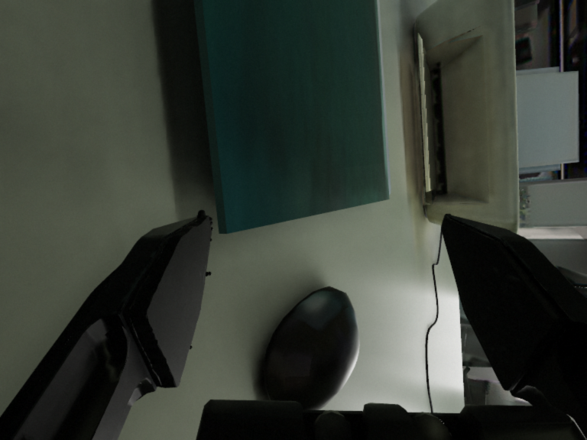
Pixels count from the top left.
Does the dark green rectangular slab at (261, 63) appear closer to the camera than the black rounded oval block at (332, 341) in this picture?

yes

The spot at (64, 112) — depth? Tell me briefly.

Somewhere near 10.3 centimetres.

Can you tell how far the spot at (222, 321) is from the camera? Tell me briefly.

About 15.9 centimetres from the camera.

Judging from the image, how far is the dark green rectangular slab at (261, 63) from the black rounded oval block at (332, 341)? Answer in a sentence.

The distance is about 16.3 centimetres.

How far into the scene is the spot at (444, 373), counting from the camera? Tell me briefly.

79.1 centimetres, roughly.

